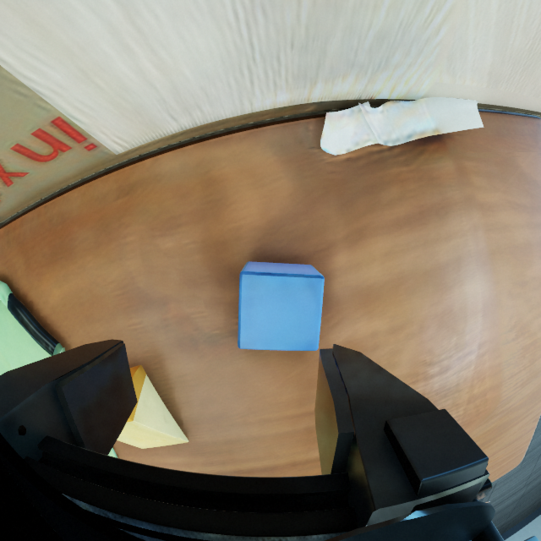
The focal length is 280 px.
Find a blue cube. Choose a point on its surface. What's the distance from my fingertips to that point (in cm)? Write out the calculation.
Where the fingertips would meet: at (219, 374), depth ≈ 7.3 cm
Blue cube: at (283, 305), depth ≈ 9.6 cm
Ahead = object depth - fingertip depth = 9.6 - 7.3 = 2.3 cm
Right of the fingertips ≈ 1.9 cm
Down from the fingertips ≈ -1.6 cm
Distance = √(ahead² + right² + down²) = √(2.3² + 1.9² + (-1.6)²) = 3.4 cm
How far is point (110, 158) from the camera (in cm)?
11.3
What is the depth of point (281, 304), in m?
0.096
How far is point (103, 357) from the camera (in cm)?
5.7
